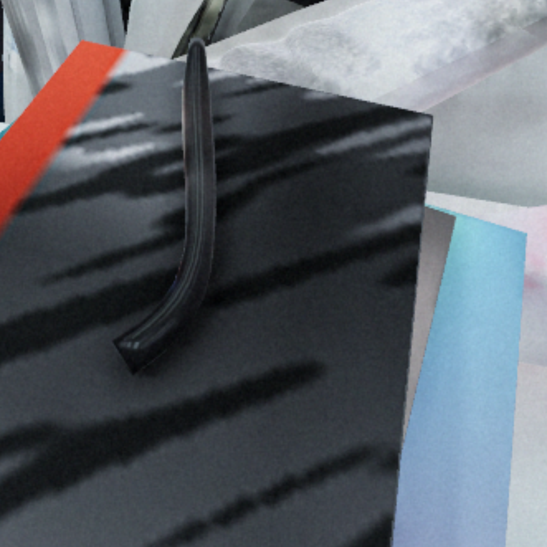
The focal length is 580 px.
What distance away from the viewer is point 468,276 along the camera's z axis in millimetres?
222

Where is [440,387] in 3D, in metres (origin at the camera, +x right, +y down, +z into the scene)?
(0.056, 0.037, 0.197)

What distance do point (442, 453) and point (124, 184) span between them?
0.129 m

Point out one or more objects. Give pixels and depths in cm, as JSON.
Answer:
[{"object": "thin black rod", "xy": [161, 321], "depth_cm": 14.7}]

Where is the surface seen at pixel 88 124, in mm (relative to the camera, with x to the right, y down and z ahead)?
(-63, -51, 196)

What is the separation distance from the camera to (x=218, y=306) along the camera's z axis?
0.527 feet

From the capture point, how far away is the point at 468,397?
0.196m

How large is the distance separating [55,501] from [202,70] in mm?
141

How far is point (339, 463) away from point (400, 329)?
0.039 meters

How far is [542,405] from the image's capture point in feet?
1.073

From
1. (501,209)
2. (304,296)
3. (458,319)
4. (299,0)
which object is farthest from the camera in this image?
(299,0)

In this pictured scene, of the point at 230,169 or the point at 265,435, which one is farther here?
the point at 230,169

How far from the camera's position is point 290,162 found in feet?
0.629

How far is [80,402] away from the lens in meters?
0.145

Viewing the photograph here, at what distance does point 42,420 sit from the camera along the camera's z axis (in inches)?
5.59

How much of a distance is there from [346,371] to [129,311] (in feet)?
0.194

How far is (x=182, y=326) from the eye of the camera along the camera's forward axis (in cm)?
15.0

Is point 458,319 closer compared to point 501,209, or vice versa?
point 458,319
